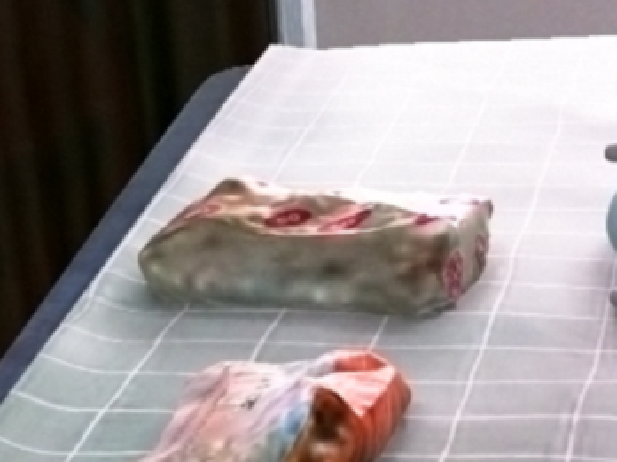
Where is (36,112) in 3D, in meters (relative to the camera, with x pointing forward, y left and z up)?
(1.525, 0.198, 0.087)

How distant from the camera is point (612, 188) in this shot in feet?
3.602

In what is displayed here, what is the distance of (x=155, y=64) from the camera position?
5.029ft

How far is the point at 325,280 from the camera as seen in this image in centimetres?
94.4

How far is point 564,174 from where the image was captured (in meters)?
1.127

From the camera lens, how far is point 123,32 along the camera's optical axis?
1.523 metres

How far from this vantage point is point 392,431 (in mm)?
805

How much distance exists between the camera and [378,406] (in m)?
0.777

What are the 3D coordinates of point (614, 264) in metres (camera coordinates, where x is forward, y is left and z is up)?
(0.987, -0.140, -0.016)

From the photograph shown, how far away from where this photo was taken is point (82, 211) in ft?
5.090

